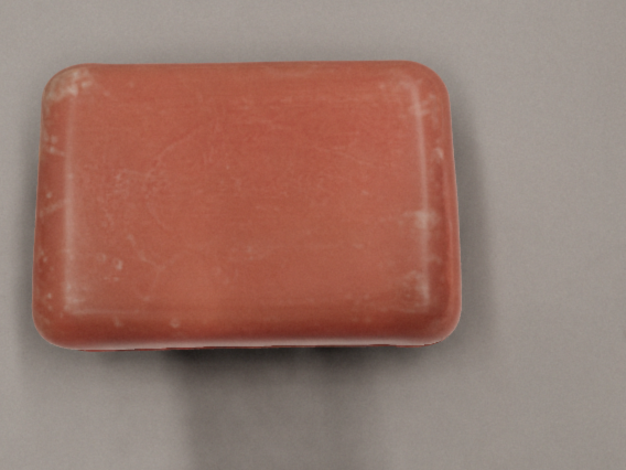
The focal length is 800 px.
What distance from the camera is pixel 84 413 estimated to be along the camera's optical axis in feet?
0.526

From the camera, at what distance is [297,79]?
0.477ft

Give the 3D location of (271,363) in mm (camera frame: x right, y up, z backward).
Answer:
(-8, -26, -163)

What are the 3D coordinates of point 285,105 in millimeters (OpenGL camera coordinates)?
(-5, 23, -144)

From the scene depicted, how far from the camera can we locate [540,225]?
0.170m

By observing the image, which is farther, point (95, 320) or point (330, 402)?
point (330, 402)

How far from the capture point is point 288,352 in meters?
0.163

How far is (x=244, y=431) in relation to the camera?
0.160 meters

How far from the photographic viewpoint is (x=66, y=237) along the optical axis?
13.8cm

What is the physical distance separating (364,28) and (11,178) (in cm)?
8.4

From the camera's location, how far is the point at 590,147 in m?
0.174

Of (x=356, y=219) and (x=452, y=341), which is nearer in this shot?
(x=356, y=219)

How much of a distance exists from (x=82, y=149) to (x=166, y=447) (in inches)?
2.42

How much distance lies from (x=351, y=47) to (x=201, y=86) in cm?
4.7

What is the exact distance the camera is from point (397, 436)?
160 millimetres

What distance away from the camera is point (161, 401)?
16.1cm

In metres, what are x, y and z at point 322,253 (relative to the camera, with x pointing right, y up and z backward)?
(0.002, -0.003, -0.138)

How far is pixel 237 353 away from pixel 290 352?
0.036 ft

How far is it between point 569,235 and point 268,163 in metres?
0.069

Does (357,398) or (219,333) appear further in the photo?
(357,398)

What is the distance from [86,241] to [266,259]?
0.103 feet
